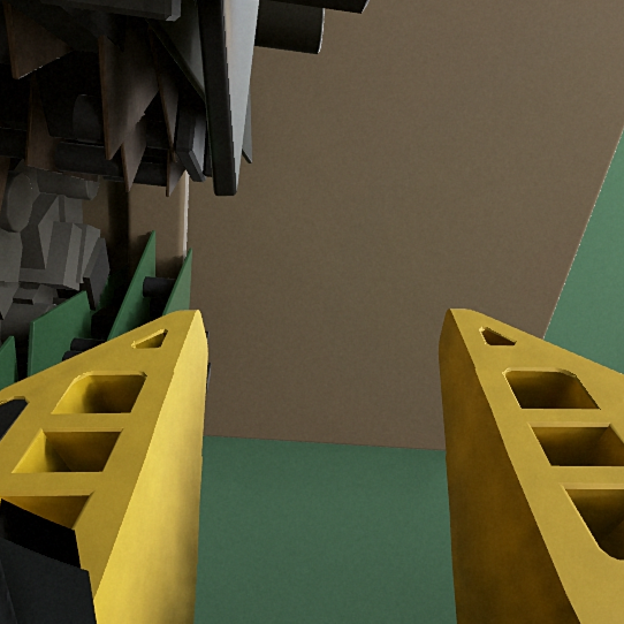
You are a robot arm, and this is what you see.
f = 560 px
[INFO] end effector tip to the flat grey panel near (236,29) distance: 7.0 cm
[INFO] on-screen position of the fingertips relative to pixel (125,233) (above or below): below
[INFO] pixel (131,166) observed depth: 22.1 cm
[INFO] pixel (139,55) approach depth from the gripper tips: 9.5 cm
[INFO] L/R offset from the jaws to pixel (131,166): 7.4 cm to the left
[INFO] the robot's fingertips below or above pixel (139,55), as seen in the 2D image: below
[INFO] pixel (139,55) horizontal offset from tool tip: 5.5 cm to the left
